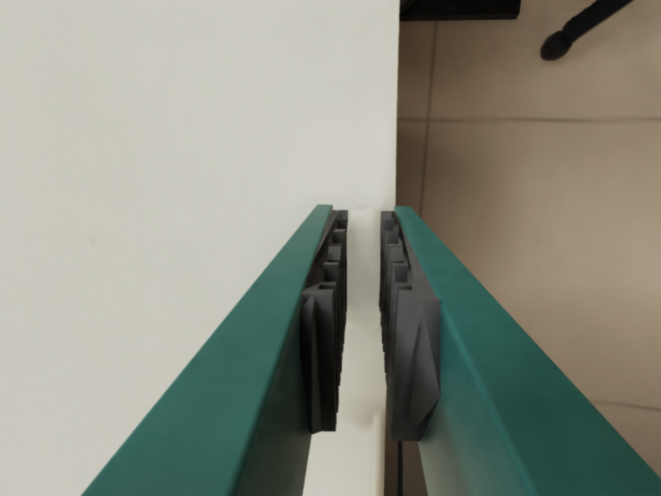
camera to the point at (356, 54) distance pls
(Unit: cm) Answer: Roughly 8.5 centimeters
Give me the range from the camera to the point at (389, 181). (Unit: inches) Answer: Roughly 3.2 inches
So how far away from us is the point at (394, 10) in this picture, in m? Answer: Roughly 0.081 meters
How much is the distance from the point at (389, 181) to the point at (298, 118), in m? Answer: Roughly 0.035 meters
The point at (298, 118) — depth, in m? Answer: Roughly 0.091 meters
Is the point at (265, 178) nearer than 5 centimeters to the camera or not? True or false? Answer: False
